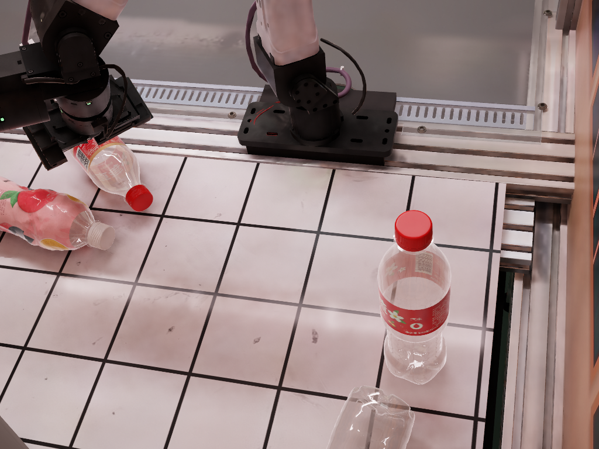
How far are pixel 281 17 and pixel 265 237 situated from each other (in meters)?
0.258

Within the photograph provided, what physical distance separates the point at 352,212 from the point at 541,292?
0.778ft

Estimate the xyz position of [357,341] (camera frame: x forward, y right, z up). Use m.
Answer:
(0.806, 0.062, -0.124)

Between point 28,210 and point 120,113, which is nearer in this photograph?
point 120,113

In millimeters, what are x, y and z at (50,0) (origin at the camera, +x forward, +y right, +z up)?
(697, -230, 206)

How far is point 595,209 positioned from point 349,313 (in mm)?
275

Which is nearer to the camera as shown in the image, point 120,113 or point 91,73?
point 91,73

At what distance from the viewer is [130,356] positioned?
2.724ft

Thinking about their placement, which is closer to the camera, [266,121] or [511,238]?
[511,238]

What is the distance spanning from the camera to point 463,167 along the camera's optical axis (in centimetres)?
92.8

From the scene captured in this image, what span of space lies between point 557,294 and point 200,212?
1.427 ft

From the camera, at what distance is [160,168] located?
0.993 m

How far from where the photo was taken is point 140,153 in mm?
1013

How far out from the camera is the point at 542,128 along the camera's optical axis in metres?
0.950

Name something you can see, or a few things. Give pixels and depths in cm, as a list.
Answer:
- clear plastic bottle [416,340]: 67.9 cm
- pink plastic bottle [51,225]: 87.8 cm

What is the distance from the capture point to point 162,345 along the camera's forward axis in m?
0.833

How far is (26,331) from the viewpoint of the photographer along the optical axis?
2.845 feet

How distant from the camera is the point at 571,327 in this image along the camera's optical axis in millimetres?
797
